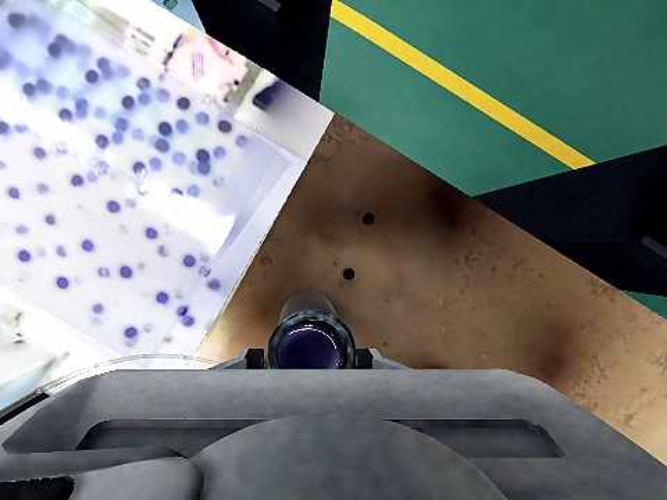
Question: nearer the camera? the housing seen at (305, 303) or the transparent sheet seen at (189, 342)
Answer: housing

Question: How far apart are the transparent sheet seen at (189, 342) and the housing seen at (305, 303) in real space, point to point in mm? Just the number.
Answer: 147

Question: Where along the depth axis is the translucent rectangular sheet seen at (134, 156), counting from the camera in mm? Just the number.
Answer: 257

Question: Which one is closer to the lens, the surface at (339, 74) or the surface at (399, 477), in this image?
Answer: surface at (399, 477)

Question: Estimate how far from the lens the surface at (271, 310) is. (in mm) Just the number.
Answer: 288

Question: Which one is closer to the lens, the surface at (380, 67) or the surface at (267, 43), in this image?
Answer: surface at (267, 43)

